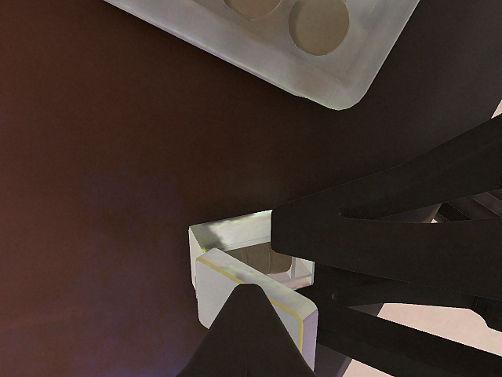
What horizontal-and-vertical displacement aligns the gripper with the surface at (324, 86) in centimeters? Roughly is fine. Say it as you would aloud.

right by one centimetre; up by four centimetres

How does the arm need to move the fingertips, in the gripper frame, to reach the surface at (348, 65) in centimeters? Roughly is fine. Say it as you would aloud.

right by two centimetres; up by four centimetres; forward by three centimetres

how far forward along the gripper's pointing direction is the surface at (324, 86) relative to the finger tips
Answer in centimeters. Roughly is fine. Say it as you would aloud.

two centimetres

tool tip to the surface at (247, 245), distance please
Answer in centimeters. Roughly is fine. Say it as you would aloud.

two centimetres

